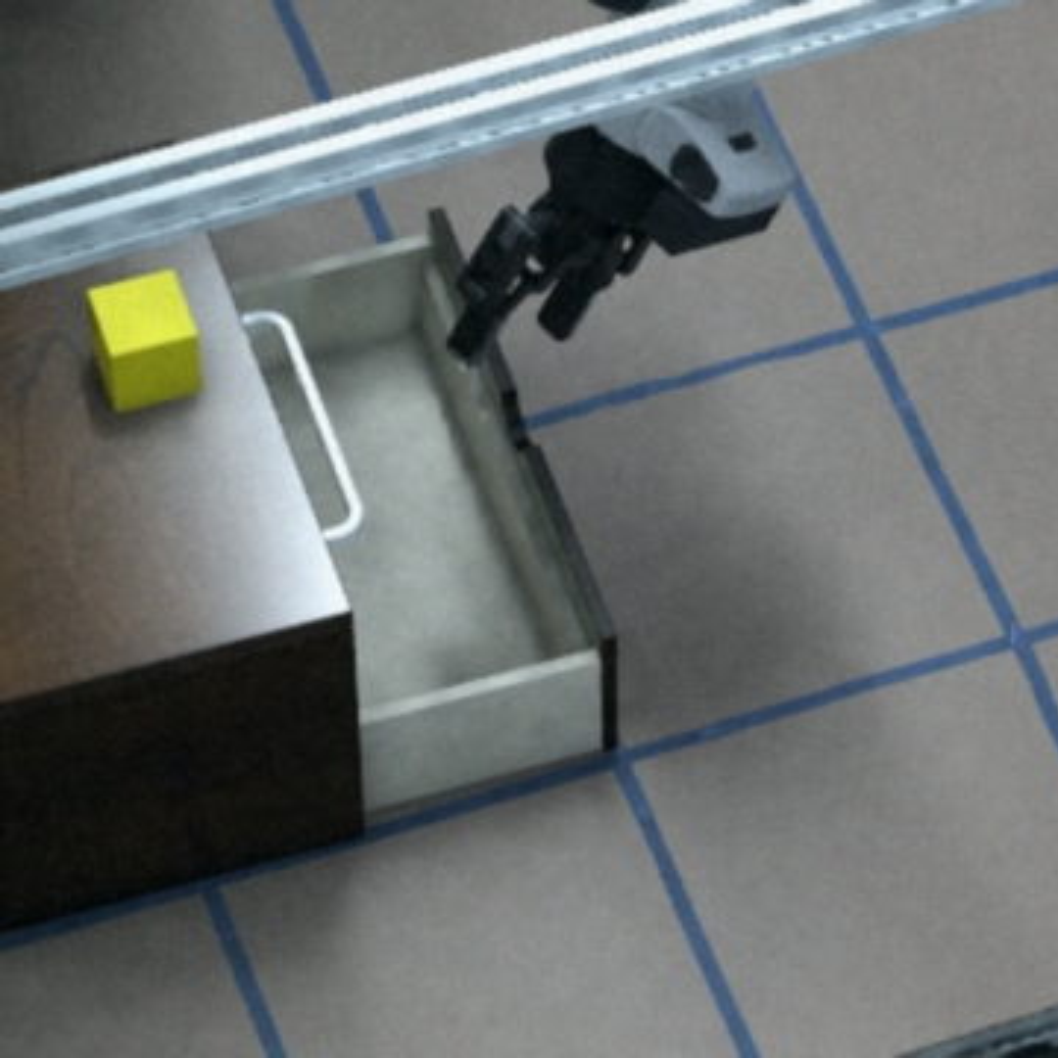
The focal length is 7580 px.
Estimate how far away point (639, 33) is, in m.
3.39
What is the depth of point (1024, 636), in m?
4.30
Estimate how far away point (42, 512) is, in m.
4.07
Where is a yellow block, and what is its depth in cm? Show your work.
Position in the image: (139, 342)
Endpoints: (129, 279), (160, 402)
Size in the image = sqrt((160 - 129)^2 + (402 - 279)^2) = 127 px
True size ≈ 6.9 cm
Distance from the camera = focal length * true size / size in the image = 7580 * 6.9 / 127 = 411.8 cm
